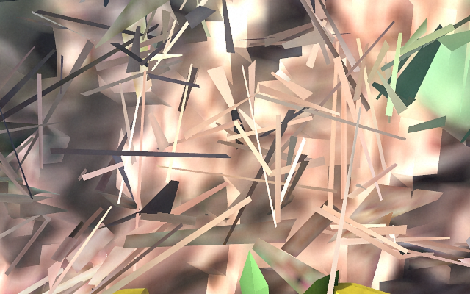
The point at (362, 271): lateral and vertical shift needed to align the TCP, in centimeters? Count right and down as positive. [2.9, -0.1]
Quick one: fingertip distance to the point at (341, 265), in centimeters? 2.9
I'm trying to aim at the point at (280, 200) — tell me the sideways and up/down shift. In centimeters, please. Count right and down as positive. [0.9, -2.2]
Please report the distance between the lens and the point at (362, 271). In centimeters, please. 10.1
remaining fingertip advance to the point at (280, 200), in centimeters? 0.7
